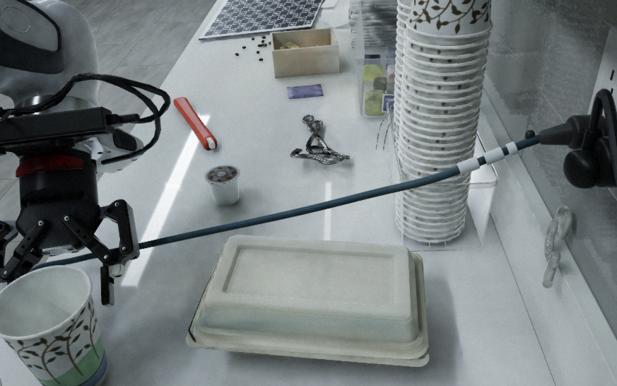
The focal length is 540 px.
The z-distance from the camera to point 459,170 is 18 inches.
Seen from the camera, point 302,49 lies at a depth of 44 inches.
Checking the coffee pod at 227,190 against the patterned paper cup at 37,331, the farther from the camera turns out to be the coffee pod.
